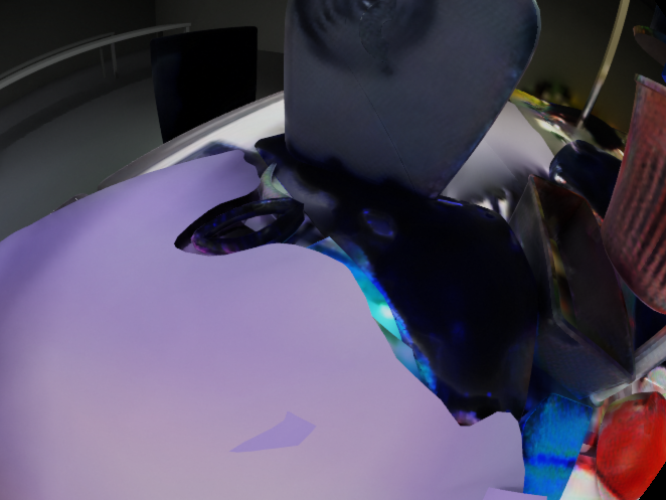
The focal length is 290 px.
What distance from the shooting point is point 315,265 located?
16.0 cm

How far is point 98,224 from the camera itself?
0.154 m

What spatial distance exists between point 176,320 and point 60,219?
0.491ft

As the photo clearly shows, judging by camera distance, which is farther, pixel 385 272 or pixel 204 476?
pixel 385 272

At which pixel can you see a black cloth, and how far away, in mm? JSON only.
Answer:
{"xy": [419, 254], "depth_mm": 181}

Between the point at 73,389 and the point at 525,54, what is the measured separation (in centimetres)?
29.7

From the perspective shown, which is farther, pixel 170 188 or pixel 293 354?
pixel 170 188

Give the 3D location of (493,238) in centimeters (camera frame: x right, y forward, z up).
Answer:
(11.4, 18.2, 0.7)

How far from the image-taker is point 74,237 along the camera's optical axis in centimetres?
14.2

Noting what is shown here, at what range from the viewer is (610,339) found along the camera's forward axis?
5.29 inches

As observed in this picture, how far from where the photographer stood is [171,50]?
0.594 m

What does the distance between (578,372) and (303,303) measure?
186 millimetres

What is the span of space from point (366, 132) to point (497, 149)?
0.343 m

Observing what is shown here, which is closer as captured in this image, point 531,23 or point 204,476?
point 204,476

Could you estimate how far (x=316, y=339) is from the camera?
130 millimetres

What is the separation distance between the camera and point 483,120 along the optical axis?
155mm

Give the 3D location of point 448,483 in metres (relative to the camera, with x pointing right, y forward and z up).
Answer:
(0.047, 0.081, -0.092)

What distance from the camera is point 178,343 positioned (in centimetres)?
11.4
